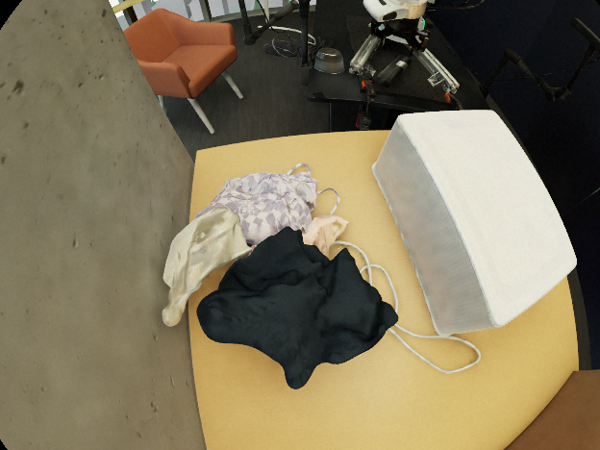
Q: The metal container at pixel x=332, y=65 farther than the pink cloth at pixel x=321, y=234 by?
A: approx. 22.5 centimetres
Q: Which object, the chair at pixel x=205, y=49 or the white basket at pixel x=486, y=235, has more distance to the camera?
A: the chair
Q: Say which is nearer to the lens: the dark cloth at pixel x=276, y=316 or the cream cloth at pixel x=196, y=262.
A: the dark cloth
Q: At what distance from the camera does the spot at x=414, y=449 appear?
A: approx. 29.9 centimetres
